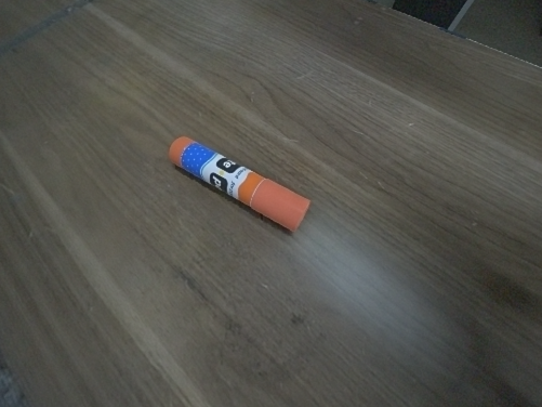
Query: What is the depth value of the spot at pixel (x=320, y=68)?
Result: It's roughly 20.3 cm from the lens.
Query: Judge whether the glue stick at pixel (x=212, y=165) lies more than 20 cm away from the camera. Yes or no?
Result: no
Query: Between the orange cylinder at pixel (x=288, y=202) and the glue stick at pixel (x=212, y=165), what's the distance?
Result: I get 6.2 cm.
Query: Depth of the spot at pixel (x=68, y=396) from the viewer?
Result: It's roughly 12.1 cm from the lens.
